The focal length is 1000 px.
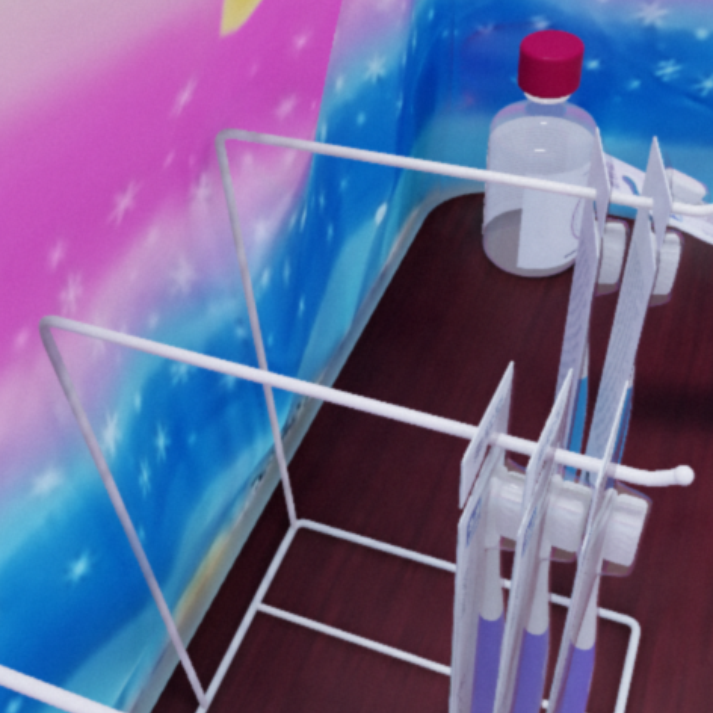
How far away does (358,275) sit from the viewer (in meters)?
0.740

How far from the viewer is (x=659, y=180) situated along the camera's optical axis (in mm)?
348

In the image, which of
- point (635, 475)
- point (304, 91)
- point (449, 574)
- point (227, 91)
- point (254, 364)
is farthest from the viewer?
point (449, 574)

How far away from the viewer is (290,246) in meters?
0.533

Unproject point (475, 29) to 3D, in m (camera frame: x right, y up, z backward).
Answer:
(0.088, 0.244, -0.747)

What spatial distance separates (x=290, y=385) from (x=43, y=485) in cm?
12.7

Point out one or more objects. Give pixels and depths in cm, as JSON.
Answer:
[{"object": "purple toothbrush packet", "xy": [570, 695], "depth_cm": 35.9}]

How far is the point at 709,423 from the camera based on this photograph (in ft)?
2.209

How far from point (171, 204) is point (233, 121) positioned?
0.149 ft

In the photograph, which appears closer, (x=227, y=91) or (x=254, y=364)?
(x=227, y=91)

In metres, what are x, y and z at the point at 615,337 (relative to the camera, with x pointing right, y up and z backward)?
(0.107, 0.008, -0.417)

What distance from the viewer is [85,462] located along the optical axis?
0.386 meters

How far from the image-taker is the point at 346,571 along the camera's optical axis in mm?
601

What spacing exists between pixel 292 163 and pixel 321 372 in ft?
0.824

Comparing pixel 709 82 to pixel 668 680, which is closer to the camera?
pixel 668 680

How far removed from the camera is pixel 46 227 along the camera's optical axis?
0.314 metres

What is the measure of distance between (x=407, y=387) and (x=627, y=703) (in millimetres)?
261

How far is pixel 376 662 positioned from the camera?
55.8 cm
